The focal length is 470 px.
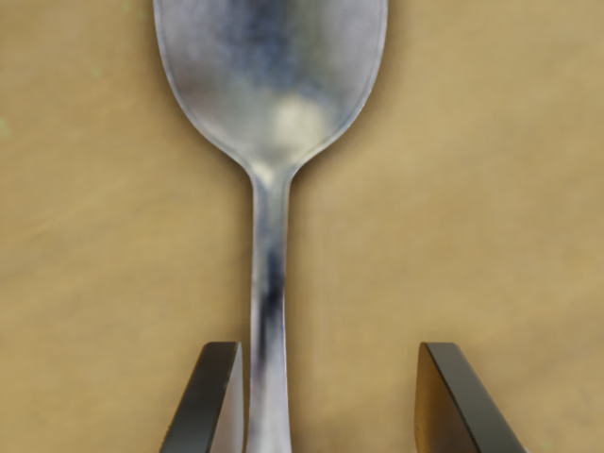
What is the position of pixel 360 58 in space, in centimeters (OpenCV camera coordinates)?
(1.1, -3.1, 8.7)

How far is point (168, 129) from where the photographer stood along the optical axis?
0.320 ft

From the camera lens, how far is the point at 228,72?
0.091m

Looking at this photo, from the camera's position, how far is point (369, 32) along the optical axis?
3.32 inches

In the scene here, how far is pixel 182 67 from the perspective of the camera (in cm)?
8.8

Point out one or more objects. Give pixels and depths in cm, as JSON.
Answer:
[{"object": "silver spoon", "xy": [279, 85], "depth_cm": 9.3}]

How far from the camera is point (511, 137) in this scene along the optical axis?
0.320ft

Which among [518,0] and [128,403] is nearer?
[518,0]

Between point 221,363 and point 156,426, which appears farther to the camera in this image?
point 156,426

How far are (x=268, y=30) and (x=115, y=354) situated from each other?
3.11 inches

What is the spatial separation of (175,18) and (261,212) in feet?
0.126

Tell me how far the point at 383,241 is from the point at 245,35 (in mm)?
51

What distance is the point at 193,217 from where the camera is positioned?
0.102 m

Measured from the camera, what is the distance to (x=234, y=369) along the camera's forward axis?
0.076 m

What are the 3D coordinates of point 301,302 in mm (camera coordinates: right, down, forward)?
(0, 17, 106)

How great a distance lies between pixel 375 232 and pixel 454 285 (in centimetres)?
2.2

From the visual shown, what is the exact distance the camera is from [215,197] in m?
0.101
